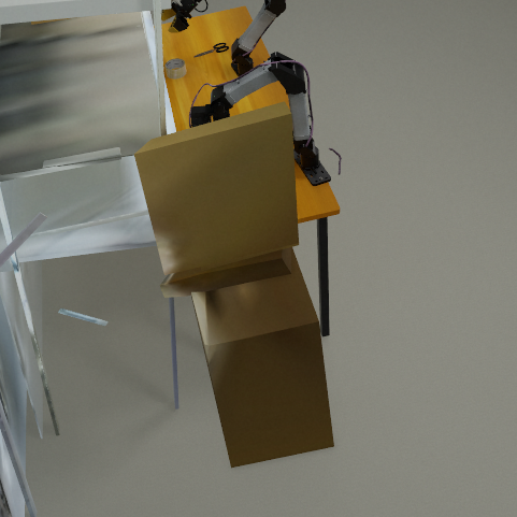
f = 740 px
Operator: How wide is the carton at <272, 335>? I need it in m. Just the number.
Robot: 0.34
